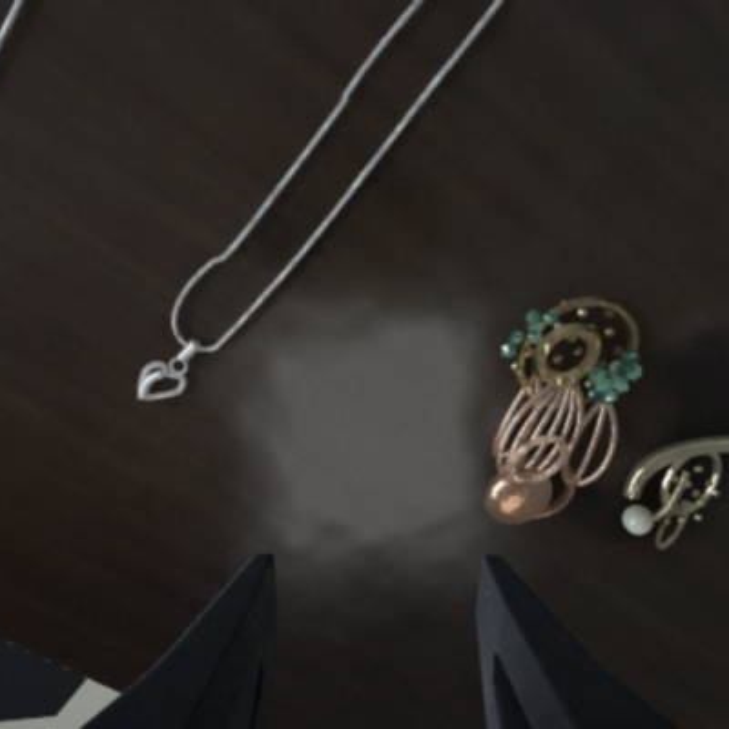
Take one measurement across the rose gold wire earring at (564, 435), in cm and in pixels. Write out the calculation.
True size ≈ 2.9 cm
Edges: (501, 423), (615, 446)
Size in pixels = √((615 - 501)² + (446 - 423)²) = 116 px
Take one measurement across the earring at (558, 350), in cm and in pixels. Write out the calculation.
True size ≈ 3.0 cm
Edges: (501, 350), (637, 350)
Size in pixels = 637 - 501 = 136 px
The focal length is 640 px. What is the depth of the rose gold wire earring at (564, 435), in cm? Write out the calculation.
Depth = focal length × true size / size in pixels = 640 × 2.9 / 116 = 16.0 cm
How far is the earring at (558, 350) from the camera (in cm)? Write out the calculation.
Depth = focal length × true size / size in pixels = 640 × 3.0 / 136 = 14.1 cm
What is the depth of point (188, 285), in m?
0.139
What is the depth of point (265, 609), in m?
0.096
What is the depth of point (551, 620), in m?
0.083
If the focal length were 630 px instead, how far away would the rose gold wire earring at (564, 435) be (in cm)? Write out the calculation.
Depth = focal length × true size / size in pixels = 630 × 2.9 / 116 = 15.8 cm
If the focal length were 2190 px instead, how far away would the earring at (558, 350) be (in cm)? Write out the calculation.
Depth = focal length × true size / size in pixels = 2190 × 3.0 / 136 = 48.3 cm
